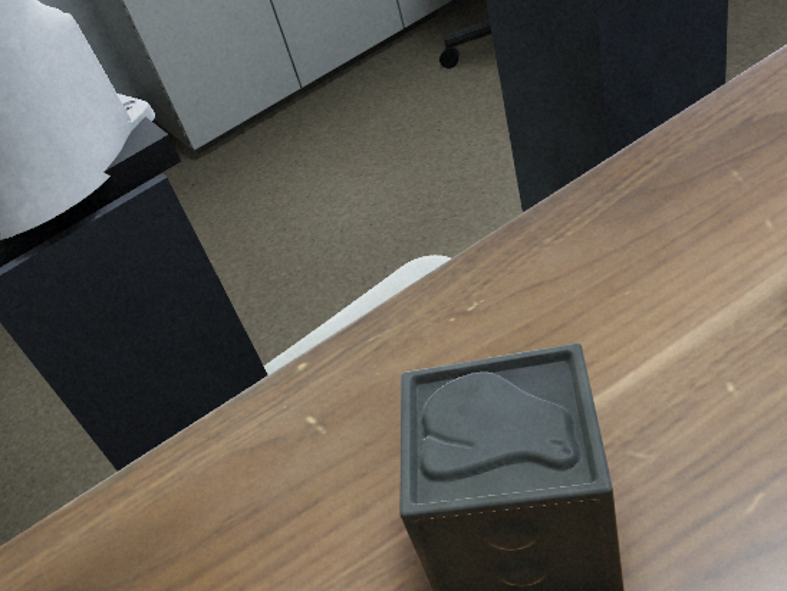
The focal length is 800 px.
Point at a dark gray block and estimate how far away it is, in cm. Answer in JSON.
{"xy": [506, 521], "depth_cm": 21.0}
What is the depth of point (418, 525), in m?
0.214
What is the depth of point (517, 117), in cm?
79.2
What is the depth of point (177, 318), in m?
0.577
